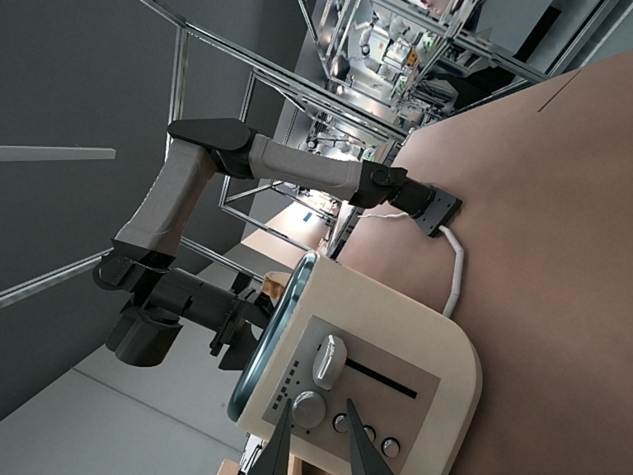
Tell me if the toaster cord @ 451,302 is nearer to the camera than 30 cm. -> Yes.
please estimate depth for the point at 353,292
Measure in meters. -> Its depth is about 0.161 m.
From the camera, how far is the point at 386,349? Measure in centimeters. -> Roughly 14.6 cm.
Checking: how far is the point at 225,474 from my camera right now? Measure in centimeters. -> Looks like 101.2 cm.
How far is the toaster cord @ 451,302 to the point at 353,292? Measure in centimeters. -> It's about 13.8 cm.
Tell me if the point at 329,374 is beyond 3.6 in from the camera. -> Yes.
